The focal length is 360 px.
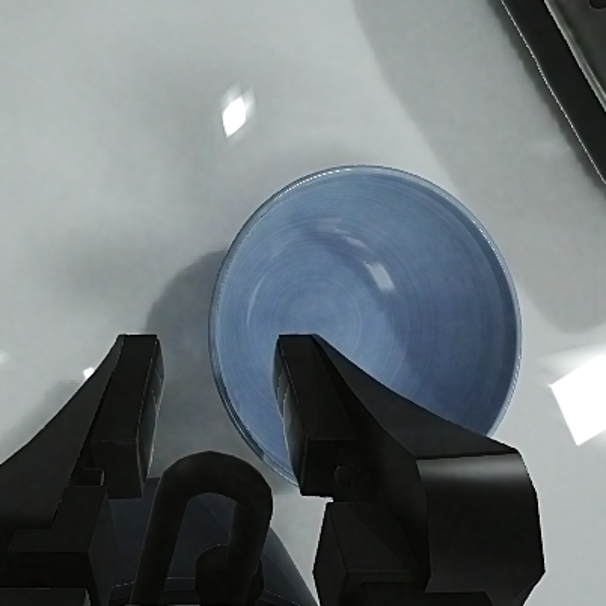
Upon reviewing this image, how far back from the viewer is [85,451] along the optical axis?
6.5cm

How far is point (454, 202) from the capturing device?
170mm

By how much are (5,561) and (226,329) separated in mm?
126

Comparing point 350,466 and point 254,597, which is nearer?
point 254,597

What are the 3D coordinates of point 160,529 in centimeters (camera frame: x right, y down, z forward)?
(-1.4, 2.1, 3.1)

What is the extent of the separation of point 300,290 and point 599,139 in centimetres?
20.0

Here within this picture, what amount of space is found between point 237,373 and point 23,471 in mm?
116

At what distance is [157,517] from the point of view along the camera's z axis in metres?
0.03

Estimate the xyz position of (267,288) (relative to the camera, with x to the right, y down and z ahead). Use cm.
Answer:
(-2.6, -0.8, 18.8)

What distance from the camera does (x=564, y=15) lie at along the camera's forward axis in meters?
0.24

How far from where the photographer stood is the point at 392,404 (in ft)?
0.27

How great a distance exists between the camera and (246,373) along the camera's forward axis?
177 millimetres

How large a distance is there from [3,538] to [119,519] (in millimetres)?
96

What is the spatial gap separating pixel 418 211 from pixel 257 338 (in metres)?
0.10

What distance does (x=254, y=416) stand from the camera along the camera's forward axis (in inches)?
6.41

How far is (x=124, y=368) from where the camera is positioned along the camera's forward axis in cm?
8.8

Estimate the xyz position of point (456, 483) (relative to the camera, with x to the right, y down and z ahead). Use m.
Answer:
(0.019, 0.026, 0.063)

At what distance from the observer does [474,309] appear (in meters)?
0.20

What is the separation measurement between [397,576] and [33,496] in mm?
60
